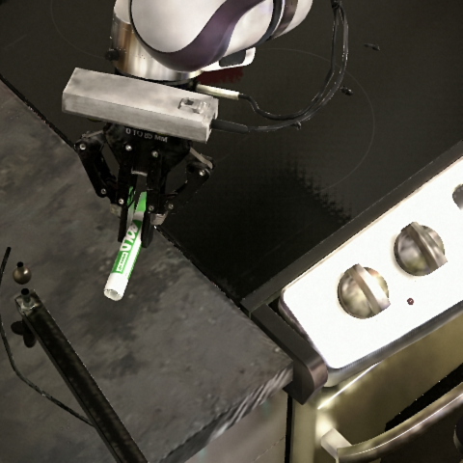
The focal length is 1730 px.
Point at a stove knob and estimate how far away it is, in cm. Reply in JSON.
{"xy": [410, 251], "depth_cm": 173.1}
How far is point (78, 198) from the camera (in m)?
1.793
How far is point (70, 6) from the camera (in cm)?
194.4
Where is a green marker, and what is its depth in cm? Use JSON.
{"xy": [120, 273], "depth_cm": 161.4}
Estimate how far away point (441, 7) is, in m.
1.921
